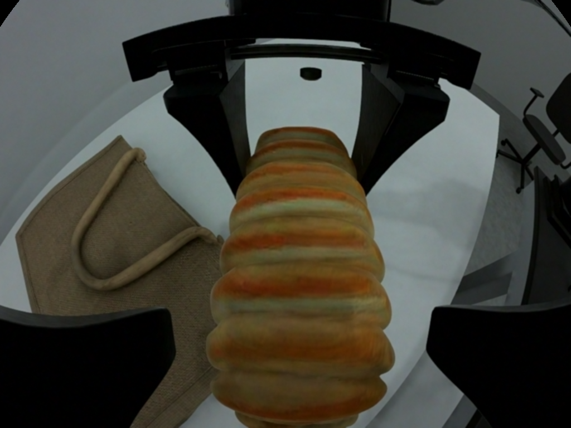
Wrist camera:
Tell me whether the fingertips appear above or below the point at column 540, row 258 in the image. The fingertips appear below the point at column 540, row 258 in the image.
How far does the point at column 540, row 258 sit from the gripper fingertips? 287mm, roughly.
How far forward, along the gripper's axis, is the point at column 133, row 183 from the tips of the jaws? 171mm more.
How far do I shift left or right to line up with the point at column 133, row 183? Just about 198mm to the left.
